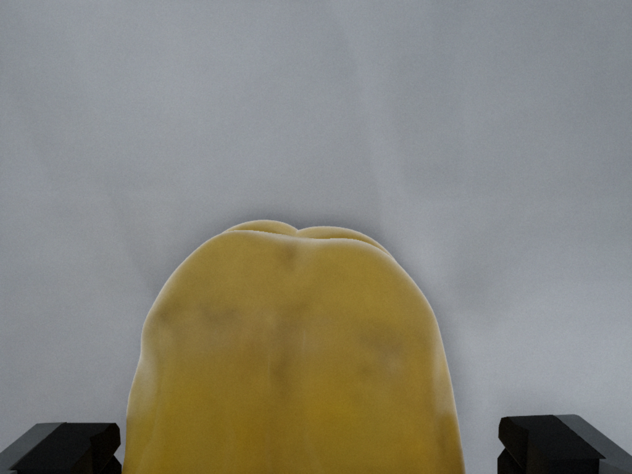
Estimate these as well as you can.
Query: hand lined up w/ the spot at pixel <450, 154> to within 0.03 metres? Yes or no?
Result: No
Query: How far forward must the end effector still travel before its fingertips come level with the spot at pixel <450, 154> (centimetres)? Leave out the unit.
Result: 2.8
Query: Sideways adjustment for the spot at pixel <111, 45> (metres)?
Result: left 0.049
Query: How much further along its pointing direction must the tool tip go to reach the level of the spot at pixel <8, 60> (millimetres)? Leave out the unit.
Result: 24
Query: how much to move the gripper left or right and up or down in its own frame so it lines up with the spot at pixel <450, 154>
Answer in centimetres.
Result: right 3.8 / up 6.4
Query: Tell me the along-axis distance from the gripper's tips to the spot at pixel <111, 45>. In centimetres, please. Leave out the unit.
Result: 2.4
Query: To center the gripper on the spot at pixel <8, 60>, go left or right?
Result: left
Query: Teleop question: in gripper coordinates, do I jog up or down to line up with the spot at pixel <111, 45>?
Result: up
